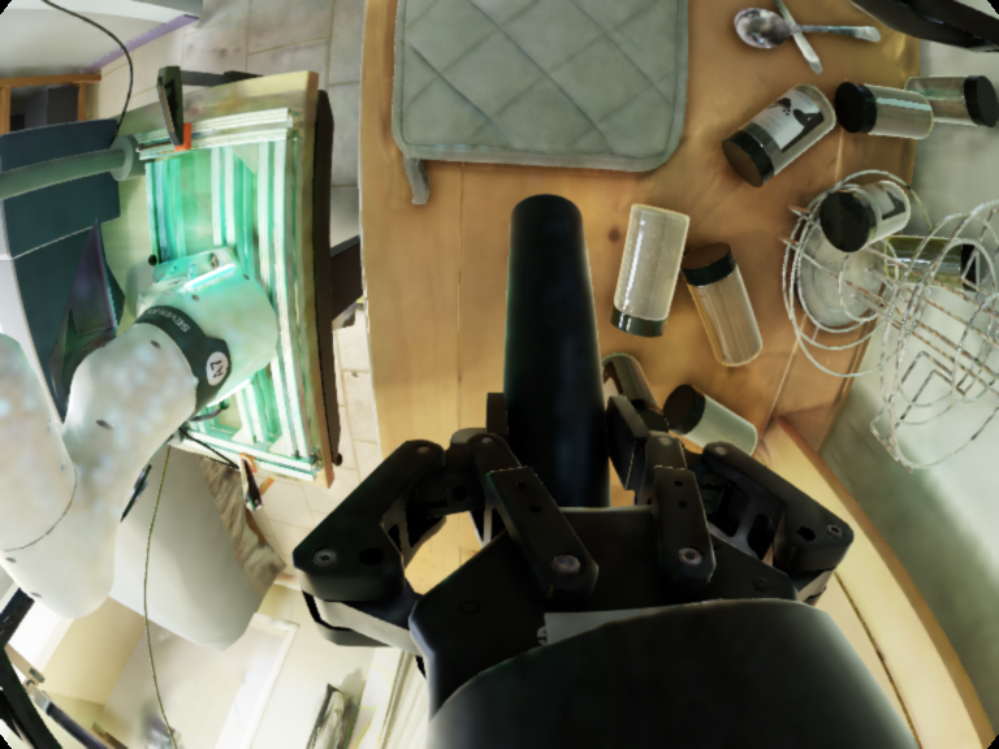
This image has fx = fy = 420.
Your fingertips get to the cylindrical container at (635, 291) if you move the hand 0.074m to the right, 0.035m up and 0.127m forward.
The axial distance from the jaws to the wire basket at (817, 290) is 0.140m.
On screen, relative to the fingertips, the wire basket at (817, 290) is higher.
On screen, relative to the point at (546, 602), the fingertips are higher.
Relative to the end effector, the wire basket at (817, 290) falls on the right.
